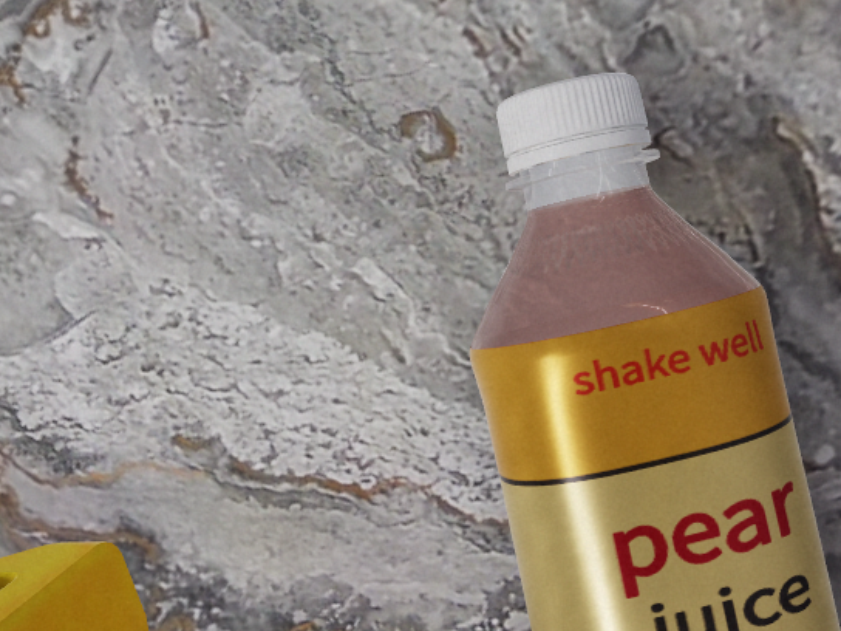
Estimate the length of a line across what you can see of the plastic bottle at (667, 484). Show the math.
Actual span ≈ 5.9 cm
Edges: (508, 519), (800, 455)
Span in pixels = sqrt((800 - 508)^2 + (519 - 455)^2) = 299 px
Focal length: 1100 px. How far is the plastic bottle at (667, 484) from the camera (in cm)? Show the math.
Distance from the camera = focal length * actual span / span in pixels = 1100 * 5.9 / 299 = 21.7 cm
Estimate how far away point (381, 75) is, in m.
0.259
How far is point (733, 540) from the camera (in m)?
0.207
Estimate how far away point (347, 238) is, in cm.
26.1
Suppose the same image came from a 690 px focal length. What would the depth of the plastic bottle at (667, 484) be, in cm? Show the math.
Distance from the camera = focal length * actual span / span in pixels = 690 * 5.9 / 299 = 13.6 cm
